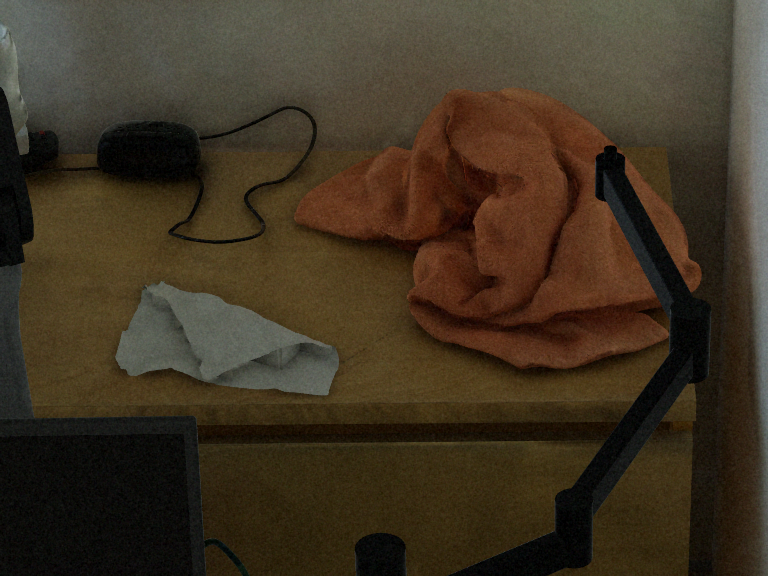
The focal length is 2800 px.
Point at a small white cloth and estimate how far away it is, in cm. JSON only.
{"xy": [166, 315], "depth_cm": 265.2}
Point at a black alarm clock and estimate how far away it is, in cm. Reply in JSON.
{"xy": [180, 144], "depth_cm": 287.2}
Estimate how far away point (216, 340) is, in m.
2.587
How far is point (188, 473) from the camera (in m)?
1.795
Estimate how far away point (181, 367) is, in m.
2.567
